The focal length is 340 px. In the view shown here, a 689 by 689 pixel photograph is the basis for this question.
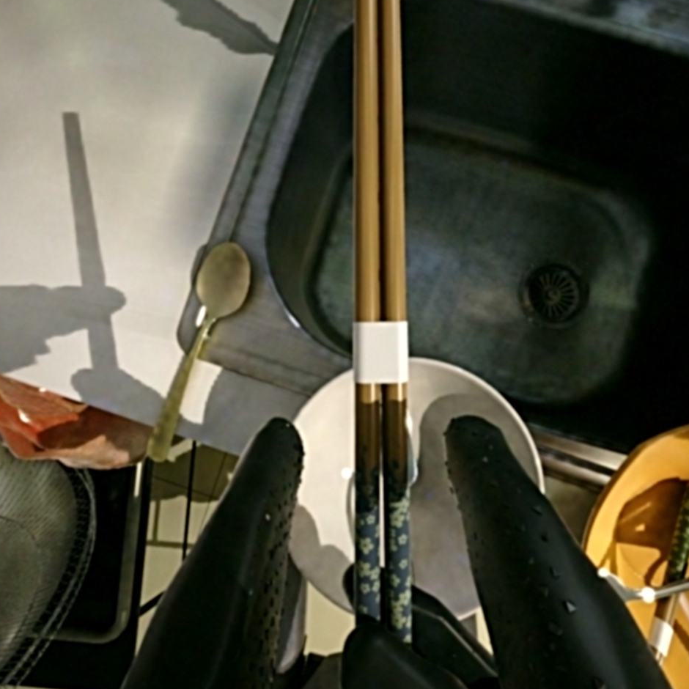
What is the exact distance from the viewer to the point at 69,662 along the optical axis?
692mm

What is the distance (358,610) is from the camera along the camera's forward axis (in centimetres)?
10.0

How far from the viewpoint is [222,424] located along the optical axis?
289mm

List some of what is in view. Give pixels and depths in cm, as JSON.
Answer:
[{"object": "metal spoon", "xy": [215, 275], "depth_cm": 29.0}]

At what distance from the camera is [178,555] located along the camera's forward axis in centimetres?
111.2

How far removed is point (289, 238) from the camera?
0.370 m

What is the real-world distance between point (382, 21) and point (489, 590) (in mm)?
131

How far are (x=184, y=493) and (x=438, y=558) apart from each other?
1.108m

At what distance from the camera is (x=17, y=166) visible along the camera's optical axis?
0.310m

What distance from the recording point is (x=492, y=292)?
48.8 centimetres

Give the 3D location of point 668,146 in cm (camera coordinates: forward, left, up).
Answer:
(37.4, -37.2, 22.7)

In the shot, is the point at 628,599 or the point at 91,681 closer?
the point at 628,599

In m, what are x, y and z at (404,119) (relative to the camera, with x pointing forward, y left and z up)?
(0.463, -0.084, 0.312)

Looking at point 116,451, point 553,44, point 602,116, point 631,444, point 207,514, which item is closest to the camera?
point 631,444

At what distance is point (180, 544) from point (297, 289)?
3.615 ft

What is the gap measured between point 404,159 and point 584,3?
239 mm

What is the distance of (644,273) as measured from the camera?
45.1 cm

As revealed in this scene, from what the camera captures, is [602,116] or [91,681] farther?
[91,681]
